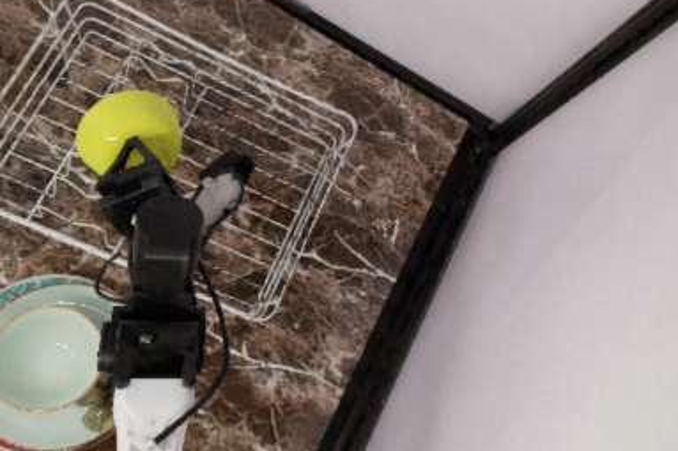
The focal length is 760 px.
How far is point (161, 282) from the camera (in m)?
0.660
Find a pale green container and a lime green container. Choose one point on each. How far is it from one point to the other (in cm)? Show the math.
Pale green container: at (64, 343), depth: about 93.3 cm
Lime green container: at (98, 151), depth: about 81.5 cm
Offset across the image: about 25.0 cm
Depth offset = 93.3 - 81.5 = 11.8 cm
Total distance = sqrt(offset across the image^2 + depth offset^2) = sqrt(25.0^2 + 11.8^2) = 27.6 cm
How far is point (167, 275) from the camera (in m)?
0.655
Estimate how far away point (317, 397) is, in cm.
105.1
